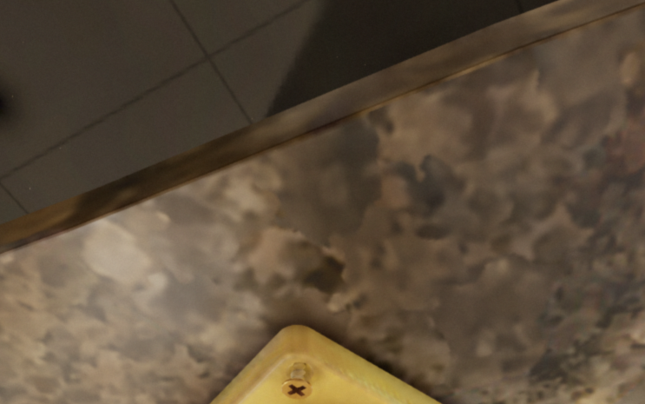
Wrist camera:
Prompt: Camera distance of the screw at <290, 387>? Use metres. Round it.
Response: Its depth is about 0.13 metres.

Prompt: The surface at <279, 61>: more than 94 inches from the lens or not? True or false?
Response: false

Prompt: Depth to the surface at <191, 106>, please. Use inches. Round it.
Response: 42 inches from the camera.

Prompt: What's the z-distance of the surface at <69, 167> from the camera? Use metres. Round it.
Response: The depth is 1.12 metres.

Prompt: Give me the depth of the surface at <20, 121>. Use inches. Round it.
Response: 42 inches, roughly.

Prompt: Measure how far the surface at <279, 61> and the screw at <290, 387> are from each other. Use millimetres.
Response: Close to 943 millimetres.

